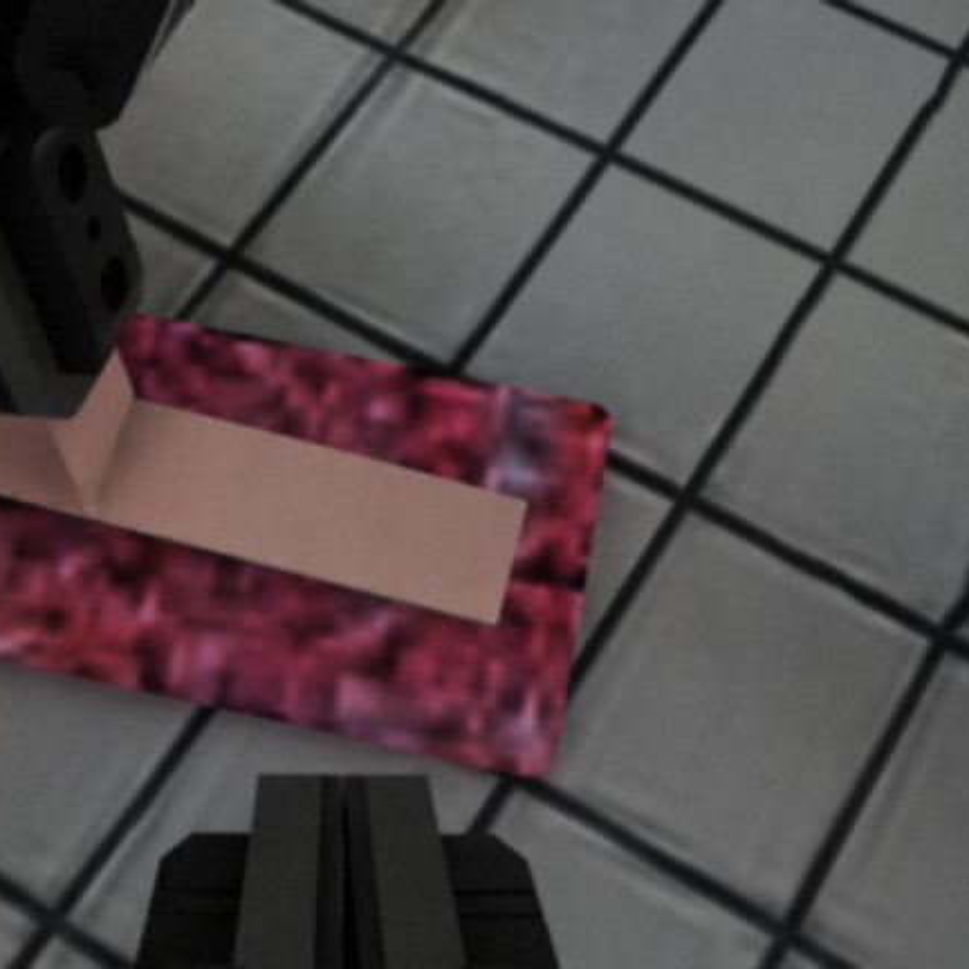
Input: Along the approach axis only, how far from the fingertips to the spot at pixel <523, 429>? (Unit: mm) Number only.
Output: 122
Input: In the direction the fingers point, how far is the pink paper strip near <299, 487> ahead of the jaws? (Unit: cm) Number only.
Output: 11.2
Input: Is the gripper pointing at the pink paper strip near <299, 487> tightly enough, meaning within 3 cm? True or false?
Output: true
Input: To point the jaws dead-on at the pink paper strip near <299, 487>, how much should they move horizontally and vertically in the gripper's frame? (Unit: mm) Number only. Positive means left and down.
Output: 4, -10
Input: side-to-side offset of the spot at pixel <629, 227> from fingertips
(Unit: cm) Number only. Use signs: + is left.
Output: -4.5
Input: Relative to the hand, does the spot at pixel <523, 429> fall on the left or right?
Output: right
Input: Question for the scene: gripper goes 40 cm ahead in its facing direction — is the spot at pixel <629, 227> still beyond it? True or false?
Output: false
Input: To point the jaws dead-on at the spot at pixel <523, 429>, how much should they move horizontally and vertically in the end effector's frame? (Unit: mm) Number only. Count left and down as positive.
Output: -27, -16
